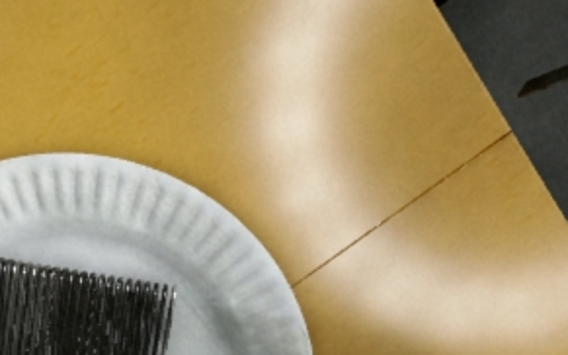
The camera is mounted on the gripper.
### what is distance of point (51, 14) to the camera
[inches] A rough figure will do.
7

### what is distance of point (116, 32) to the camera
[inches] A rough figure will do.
7

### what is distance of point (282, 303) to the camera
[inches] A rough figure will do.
7

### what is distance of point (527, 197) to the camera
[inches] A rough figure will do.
9

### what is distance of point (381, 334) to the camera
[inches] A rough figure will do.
8

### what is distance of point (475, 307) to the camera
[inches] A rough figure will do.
8

